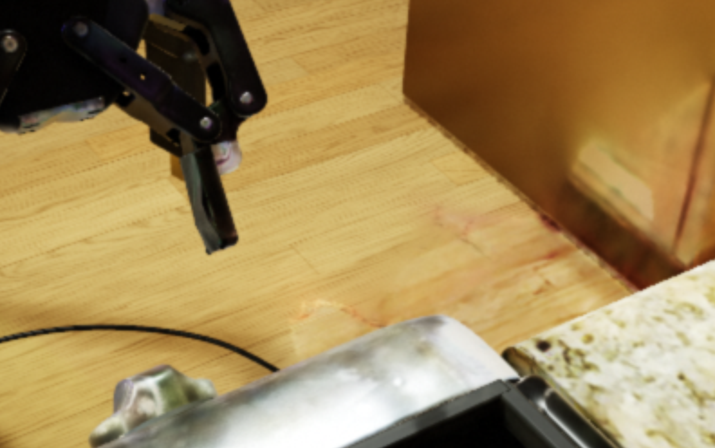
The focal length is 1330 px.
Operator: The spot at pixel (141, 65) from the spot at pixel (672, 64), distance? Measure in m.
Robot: 1.39 m
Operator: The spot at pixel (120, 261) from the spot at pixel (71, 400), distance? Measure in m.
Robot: 0.29 m
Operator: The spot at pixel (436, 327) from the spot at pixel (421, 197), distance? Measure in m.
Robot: 1.66 m
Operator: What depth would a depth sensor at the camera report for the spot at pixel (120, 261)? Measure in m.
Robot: 1.98 m
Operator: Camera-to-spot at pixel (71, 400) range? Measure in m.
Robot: 1.75 m
